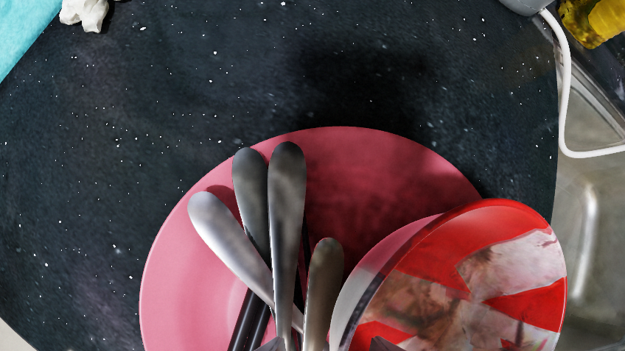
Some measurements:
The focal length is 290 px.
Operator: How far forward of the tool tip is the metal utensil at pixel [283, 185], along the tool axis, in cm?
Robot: Around 5.4 centimeters.
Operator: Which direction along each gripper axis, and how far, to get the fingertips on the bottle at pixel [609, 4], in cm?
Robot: Right 35.2 centimeters; up 19.8 centimeters; forward 18.0 centimeters.
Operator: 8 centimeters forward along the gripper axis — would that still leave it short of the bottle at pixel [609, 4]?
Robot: Yep.
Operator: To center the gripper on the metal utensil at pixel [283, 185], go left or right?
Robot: Left.
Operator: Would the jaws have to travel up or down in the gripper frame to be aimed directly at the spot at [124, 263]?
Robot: Down.
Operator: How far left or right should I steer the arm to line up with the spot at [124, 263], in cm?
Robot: Left 11.7 centimeters.
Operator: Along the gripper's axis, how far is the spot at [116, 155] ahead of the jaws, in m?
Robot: Around 0.076 meters.
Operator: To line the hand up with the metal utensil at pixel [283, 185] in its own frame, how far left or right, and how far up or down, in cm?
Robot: Left 1.9 centimeters; up 3.8 centimeters.
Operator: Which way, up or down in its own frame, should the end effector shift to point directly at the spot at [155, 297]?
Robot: Down.
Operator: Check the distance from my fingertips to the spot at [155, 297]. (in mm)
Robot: Around 90 millimeters.
